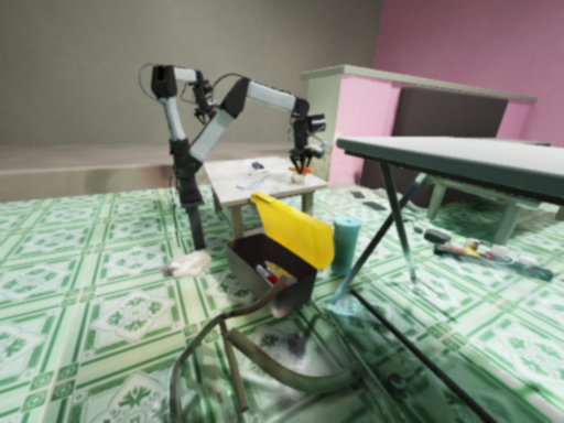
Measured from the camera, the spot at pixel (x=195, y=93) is 1327 millimeters away.
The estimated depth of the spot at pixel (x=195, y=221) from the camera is 980 millimeters.
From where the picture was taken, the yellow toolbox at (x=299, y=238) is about 746 millimeters away.
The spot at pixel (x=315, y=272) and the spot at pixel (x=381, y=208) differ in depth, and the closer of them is the spot at pixel (x=315, y=272).
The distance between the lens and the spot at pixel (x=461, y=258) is 1041 millimeters.
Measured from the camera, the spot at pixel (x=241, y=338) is 515 millimeters away.
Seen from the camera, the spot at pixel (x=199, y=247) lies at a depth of 1030 millimeters.
